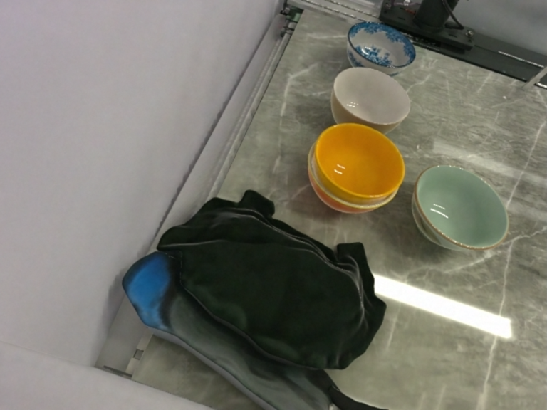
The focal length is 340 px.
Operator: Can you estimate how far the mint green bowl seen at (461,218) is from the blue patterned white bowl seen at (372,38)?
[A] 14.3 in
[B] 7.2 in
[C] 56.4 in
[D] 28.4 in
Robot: A
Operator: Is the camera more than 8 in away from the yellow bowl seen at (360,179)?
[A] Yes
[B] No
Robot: A
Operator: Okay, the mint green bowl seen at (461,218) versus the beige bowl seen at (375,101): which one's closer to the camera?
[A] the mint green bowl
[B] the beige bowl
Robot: A
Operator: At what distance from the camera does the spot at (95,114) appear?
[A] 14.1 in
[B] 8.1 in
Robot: B
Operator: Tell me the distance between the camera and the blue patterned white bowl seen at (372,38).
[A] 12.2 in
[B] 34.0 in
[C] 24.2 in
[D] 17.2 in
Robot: C
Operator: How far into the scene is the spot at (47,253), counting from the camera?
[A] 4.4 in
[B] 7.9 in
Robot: B
